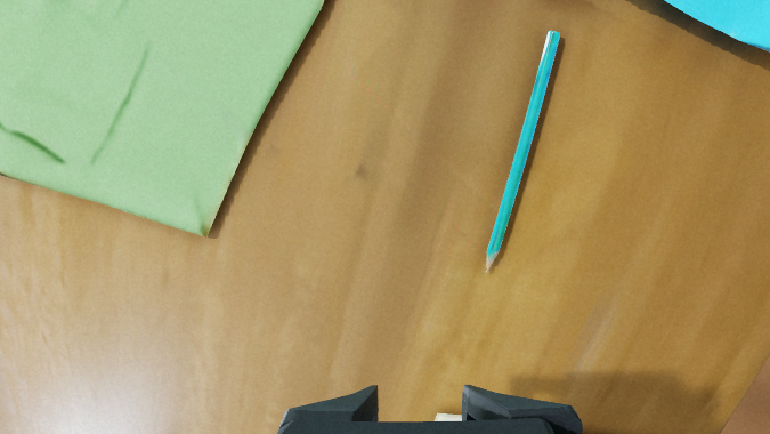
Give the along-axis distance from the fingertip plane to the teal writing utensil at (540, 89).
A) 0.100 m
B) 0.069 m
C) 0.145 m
B) 0.069 m
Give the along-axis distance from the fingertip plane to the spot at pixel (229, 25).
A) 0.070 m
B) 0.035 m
A) 0.070 m
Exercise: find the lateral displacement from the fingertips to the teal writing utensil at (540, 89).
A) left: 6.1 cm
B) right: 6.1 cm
B) right: 6.1 cm
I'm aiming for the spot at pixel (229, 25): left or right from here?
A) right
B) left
B) left
